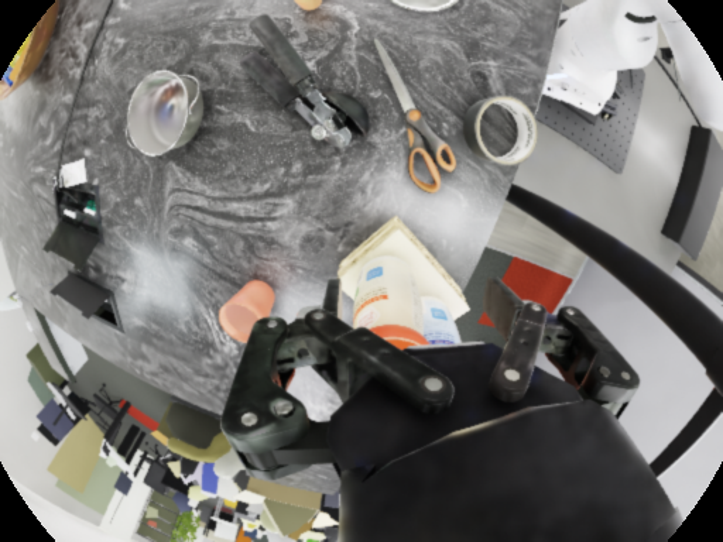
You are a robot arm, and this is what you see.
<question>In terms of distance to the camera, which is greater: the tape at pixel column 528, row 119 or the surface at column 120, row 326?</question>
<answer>surface at column 120, row 326</answer>
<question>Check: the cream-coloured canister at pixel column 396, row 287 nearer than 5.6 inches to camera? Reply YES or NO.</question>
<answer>NO</answer>
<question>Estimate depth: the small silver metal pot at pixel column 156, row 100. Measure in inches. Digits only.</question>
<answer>11.8</answer>
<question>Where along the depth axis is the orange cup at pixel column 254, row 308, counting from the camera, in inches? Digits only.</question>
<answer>14.8</answer>
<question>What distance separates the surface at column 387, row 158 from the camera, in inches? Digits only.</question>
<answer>13.6</answer>
